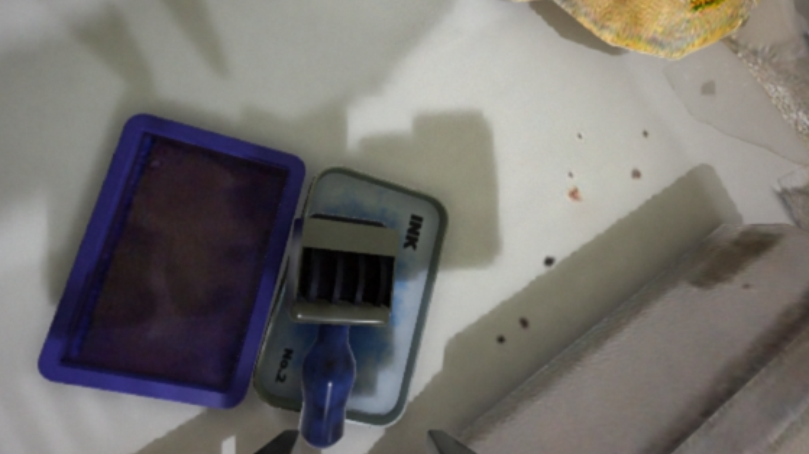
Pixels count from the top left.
(1) quick check: the spot at (230, 327) left or right of the tool tip
Solution: left
(2) Identify the one nearer the gripper fingertips: the spot at (594, 388) or the stamp seen at (361, 281).
Solution: stamp seen at (361, 281)
(3) Sideways move to line up with the spot at (340, 353), please. [inches] Leave out the unit. Count right as positive.
Solution: -0.3
